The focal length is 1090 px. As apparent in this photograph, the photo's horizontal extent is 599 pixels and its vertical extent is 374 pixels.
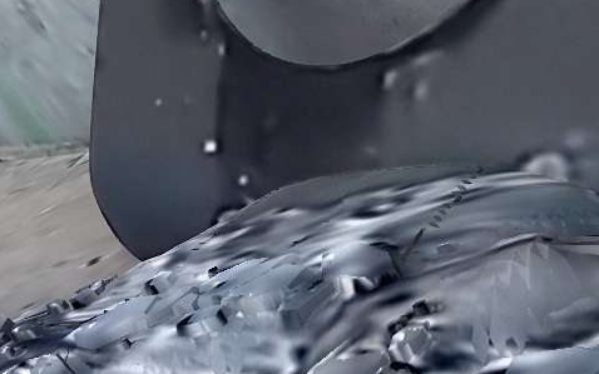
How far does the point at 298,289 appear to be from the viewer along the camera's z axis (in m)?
0.35

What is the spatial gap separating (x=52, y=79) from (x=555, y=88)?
16.97 inches

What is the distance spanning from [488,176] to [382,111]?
0.189ft

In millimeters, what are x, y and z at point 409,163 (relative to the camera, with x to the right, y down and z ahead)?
(41, -9, 410)

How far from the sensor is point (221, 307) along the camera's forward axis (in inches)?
14.15

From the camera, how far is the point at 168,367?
0.36 meters

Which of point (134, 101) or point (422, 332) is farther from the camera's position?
point (134, 101)

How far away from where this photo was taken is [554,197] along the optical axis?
0.36 metres

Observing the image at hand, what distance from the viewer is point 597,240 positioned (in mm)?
325

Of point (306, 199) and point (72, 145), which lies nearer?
point (306, 199)

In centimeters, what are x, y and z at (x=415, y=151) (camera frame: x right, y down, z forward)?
(4.3, -1.3, 40.9)

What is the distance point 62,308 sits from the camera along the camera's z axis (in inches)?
16.37

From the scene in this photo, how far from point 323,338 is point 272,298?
2.6cm

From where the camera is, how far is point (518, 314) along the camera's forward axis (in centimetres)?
31.4

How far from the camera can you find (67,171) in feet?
2.35

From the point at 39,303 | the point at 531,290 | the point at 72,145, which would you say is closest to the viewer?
the point at 531,290

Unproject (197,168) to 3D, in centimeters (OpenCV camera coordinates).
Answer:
(-4.6, -0.8, 48.4)

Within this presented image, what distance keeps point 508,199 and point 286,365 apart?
9.2 centimetres

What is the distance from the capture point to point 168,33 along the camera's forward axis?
50.1 centimetres

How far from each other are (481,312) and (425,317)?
17mm

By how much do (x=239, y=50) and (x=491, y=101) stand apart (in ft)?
0.42

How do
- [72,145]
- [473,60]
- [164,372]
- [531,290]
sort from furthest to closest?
1. [72,145]
2. [473,60]
3. [164,372]
4. [531,290]

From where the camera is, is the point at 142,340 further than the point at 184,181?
No
